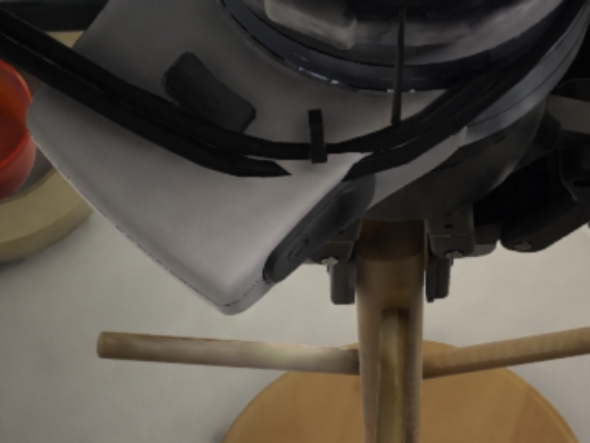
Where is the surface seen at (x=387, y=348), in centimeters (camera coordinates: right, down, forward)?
(2.7, 3.6, 75.4)

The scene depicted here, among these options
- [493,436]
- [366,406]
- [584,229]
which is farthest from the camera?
[584,229]

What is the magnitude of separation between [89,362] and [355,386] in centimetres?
11.9

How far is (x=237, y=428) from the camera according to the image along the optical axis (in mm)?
1059

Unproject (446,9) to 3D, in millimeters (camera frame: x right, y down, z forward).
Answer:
(30, -41, 517)

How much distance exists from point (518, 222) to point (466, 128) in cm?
14.5

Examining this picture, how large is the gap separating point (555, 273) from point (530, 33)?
581mm

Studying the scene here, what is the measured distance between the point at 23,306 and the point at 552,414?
229 mm

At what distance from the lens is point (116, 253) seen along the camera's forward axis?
3.689ft

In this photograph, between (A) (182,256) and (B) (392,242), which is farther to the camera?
(B) (392,242)

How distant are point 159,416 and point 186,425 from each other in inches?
0.48

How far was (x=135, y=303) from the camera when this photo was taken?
1115 millimetres

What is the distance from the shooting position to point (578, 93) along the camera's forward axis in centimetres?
67.5

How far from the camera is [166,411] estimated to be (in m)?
1.097

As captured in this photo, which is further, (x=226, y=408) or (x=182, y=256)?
(x=226, y=408)

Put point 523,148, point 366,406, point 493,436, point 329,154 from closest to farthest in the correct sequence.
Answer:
point 329,154 → point 523,148 → point 366,406 → point 493,436

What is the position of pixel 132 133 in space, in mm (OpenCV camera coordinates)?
(-34, -18, 552)

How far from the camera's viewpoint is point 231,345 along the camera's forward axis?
2.720ft

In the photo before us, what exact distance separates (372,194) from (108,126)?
5.8 cm

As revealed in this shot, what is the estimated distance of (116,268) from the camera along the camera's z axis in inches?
44.16

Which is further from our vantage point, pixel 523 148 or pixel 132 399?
pixel 132 399

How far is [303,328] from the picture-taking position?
1.109m

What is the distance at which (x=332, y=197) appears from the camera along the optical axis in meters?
0.548
